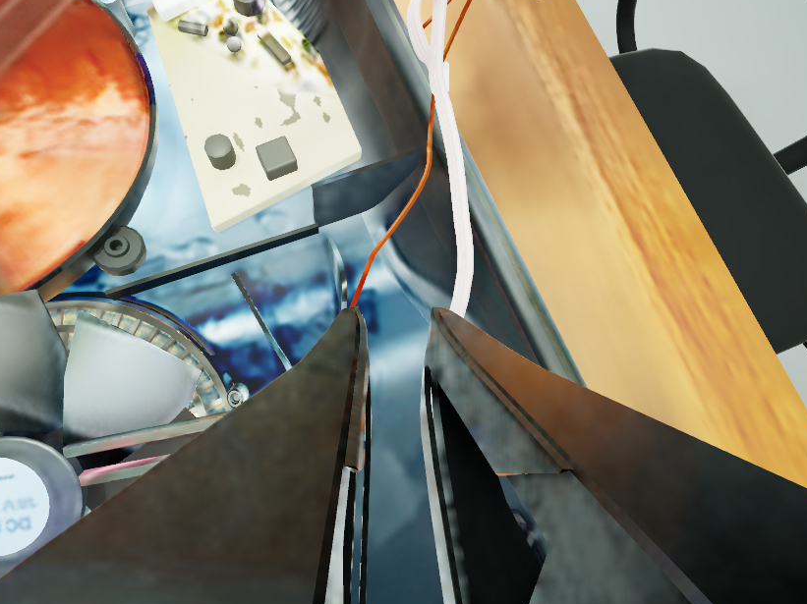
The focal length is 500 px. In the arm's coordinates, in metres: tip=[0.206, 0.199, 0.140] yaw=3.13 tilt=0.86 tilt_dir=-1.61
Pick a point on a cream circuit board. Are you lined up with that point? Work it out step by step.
Cream circuit board: pixel (279, 99)
Going straight down, the gripper lands at: (369, 377)
Gap right in the image ≈ -0.034 m
Gap up in the image ≈ 0.109 m
Image right, in the arm's axes = (cos(yaw), sin(yaw)) = (cos(3.13), sin(3.13)) = (-1.000, 0.012)
Image up, in the arm's axes = (-sin(yaw), cos(yaw)) = (-0.012, -1.000)
Move = gap right × image right + gap up × image up = -0.034 × (-1.000, 0.012) + 0.109 × (-0.012, -1.000) = (0.033, -0.109) m
Goal = tip + move = (0.206, 0.199) + (0.033, -0.109) = (0.239, 0.090) m
Length of the move = √(0.033² + (-0.109)²) = 0.114 m
Lined up (within 0.02 m)? 0.114 ≥ 0.02, so no
